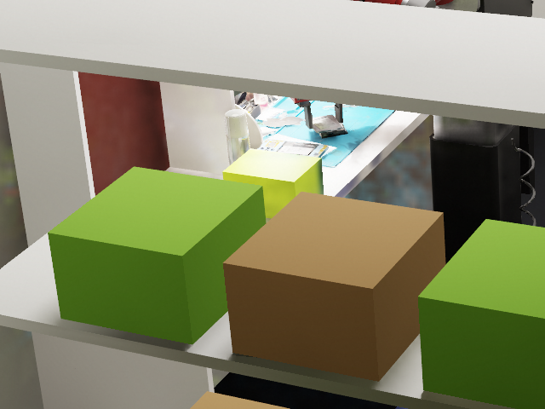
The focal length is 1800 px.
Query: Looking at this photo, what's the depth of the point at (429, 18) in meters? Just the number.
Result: 2.3
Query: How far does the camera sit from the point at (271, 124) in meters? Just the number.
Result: 4.3
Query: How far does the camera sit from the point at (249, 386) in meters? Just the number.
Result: 4.7
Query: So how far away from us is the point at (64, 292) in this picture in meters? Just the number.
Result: 2.4
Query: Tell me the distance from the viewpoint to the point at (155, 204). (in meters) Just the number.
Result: 2.5
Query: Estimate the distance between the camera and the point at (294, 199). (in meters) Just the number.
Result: 2.4
